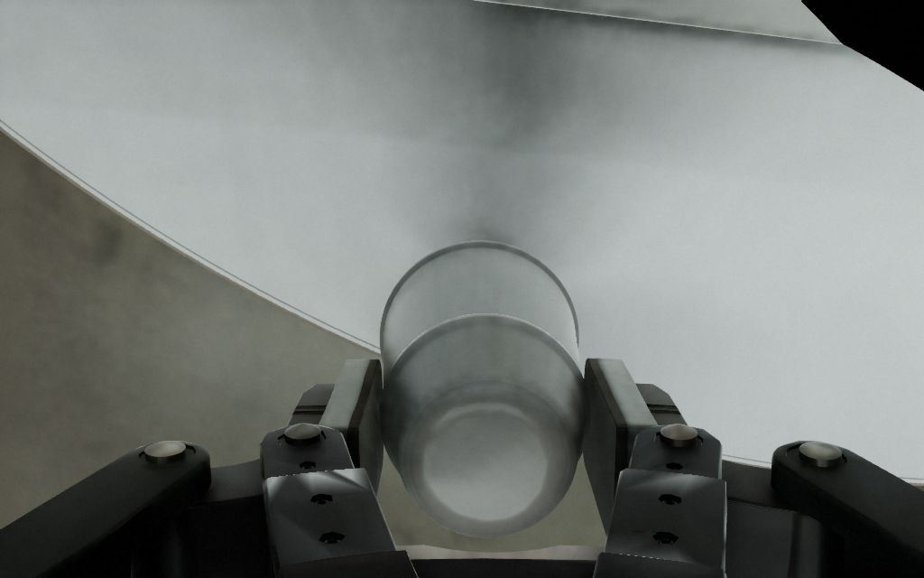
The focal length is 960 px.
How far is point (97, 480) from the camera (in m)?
0.13
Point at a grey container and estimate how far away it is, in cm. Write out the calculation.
Position in the image: (445, 330)
Opposite edges: (383, 389), (587, 389)
Span in pixels = 587 - 383 = 204 px
True span ~ 3.6 cm
Distance = focal length * true span / span in pixels = 960 * 3.6 / 204 = 16.9 cm
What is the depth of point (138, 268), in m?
1.02
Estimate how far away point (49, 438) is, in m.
1.07
